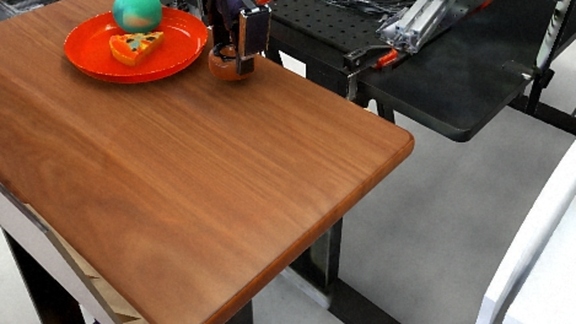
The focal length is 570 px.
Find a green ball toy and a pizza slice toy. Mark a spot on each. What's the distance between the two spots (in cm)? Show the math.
Green ball toy: pixel (132, 7), depth: about 77.4 cm
Pizza slice toy: pixel (133, 46), depth: about 75.3 cm
Gap across the image: about 5.4 cm
Depth gap = 77.4 - 75.3 = 2.1 cm
Distance = sqrt(gap across the image^2 + depth gap^2) = sqrt(5.4^2 + 2.1^2) = 5.8 cm
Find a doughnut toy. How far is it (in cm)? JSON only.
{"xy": [217, 55], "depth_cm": 70.5}
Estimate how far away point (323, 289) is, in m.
1.306
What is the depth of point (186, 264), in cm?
50.3
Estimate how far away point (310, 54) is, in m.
0.881
